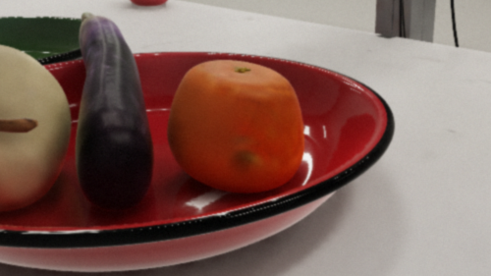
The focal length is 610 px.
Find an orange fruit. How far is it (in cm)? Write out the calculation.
Position in the image: (230, 134)
Endpoints: (167, 126), (303, 126)
Apparent size = 303 - 167 = 136 px
Physical size ≈ 6.2 cm
Distance from the camera = focal length * physical size / apparent size = 610 * 6.2 / 136 = 27.8 cm
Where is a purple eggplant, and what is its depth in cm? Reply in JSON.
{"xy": [126, 152], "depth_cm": 24.5}
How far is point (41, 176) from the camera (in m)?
0.260
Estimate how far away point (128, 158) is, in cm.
24.5
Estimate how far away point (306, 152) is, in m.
0.316
